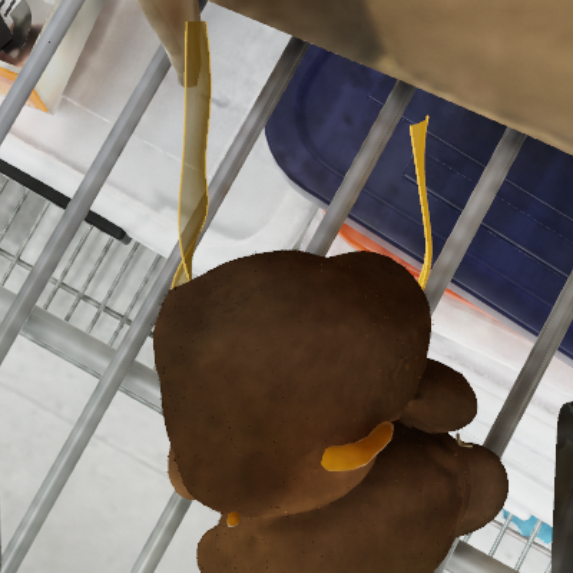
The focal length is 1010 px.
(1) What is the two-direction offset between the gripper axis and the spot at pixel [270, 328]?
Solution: Left: 0.1 cm / up: 1.5 cm
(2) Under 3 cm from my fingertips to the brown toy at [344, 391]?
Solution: Yes
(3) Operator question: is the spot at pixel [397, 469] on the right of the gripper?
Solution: Yes
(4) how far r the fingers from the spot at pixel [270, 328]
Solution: 1.8 cm
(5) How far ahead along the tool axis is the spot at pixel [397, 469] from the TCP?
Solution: 1.7 cm
